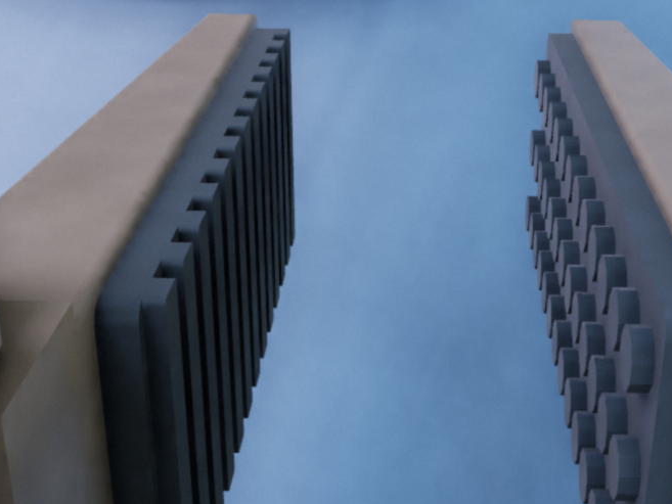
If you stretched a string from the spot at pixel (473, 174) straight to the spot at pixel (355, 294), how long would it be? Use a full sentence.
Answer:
Measured in 3D, the distance from the spot at pixel (473, 174) to the spot at pixel (355, 294) is 0.8 in.
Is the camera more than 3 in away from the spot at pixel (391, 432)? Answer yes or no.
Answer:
yes
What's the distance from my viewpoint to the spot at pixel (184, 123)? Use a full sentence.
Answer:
The camera is separated from the spot at pixel (184, 123) by 2.9 in.
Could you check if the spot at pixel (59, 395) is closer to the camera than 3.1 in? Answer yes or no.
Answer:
yes
